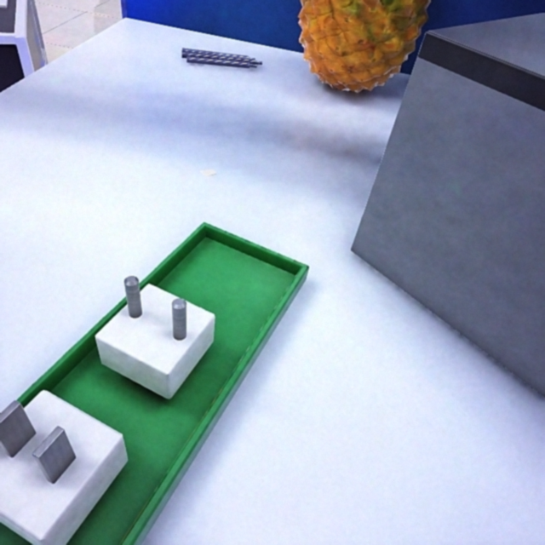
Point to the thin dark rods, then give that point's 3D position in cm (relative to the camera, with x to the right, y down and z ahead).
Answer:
(197, 60), at (-6.0, -17.0, 34.6)

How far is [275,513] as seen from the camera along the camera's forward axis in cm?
12.0

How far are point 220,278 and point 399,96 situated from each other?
268mm

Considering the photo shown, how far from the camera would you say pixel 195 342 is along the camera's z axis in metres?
0.129

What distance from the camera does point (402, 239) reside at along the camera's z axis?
0.177 m

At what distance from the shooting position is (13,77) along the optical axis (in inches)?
50.25

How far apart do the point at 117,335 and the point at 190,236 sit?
0.068m

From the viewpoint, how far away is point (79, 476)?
0.319 ft

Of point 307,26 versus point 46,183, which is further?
point 307,26

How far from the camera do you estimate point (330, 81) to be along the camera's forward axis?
331mm

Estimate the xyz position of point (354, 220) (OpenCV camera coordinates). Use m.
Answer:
(0.043, -0.027, 0.224)

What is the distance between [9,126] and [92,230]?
4.23 inches

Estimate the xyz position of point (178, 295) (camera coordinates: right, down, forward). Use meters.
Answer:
(-0.036, 0.009, 0.167)

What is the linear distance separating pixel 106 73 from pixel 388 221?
248 millimetres

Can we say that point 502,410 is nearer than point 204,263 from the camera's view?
Yes

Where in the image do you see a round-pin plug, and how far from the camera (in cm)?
(165, 347), 12.5 cm

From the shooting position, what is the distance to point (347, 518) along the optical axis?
0.121 meters

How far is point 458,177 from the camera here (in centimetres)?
14.9
